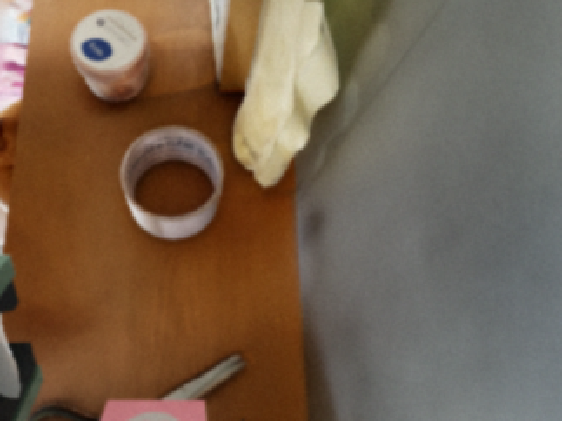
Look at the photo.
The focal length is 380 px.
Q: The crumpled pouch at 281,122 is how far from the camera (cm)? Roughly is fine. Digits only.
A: 28
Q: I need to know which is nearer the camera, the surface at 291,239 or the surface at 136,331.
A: surface at 136,331
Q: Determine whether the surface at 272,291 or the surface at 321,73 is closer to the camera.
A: surface at 321,73
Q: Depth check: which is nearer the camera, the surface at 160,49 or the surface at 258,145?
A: surface at 258,145
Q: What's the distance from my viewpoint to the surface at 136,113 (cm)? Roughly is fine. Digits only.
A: 38
